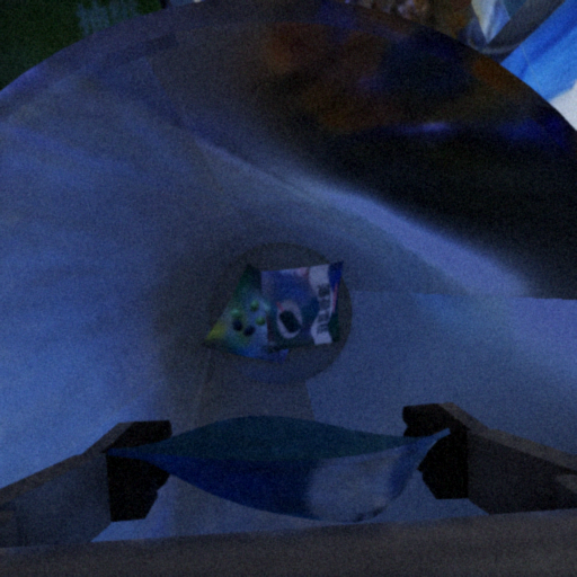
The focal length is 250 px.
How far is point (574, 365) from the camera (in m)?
0.093
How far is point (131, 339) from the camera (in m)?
0.170
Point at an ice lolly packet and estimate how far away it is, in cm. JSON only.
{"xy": [247, 323], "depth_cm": 28.1}
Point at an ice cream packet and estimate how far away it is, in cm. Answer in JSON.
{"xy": [337, 467], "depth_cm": 5.5}
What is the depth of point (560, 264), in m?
0.088
